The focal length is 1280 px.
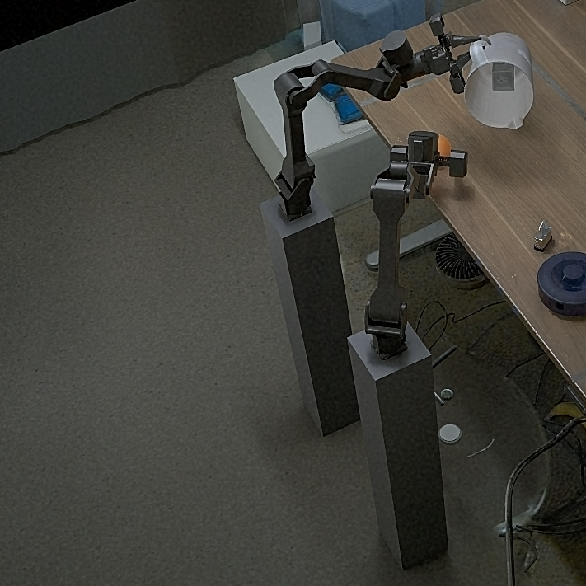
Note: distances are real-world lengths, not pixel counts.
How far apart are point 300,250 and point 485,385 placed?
92.7 centimetres

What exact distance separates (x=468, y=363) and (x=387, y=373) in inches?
43.79

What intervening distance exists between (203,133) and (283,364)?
115.2cm

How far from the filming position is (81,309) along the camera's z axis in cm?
423.4

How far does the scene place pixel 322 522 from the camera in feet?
11.766

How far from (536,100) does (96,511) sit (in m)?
1.700

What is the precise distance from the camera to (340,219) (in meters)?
4.341

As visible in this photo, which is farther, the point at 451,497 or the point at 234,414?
the point at 234,414

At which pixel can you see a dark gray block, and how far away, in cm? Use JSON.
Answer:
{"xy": [502, 82], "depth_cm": 314.2}

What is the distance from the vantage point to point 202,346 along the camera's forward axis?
4060 millimetres

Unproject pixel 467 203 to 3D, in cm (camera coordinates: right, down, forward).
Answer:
(42.6, -21.9, 311.1)

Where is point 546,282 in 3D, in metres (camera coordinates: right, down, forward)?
(0.566, -0.024, 2.848)

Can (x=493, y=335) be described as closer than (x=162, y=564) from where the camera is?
No

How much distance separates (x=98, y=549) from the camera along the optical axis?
362.7cm

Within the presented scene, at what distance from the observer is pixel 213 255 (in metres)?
4.314

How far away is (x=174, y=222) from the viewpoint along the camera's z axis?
4.439 meters

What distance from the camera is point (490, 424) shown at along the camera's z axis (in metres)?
3.723

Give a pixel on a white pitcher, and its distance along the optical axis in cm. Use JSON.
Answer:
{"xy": [480, 86], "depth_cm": 314.4}

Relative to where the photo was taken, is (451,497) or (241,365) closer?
(451,497)

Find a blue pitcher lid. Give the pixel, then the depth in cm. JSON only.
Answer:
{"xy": [569, 274], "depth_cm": 283.6}
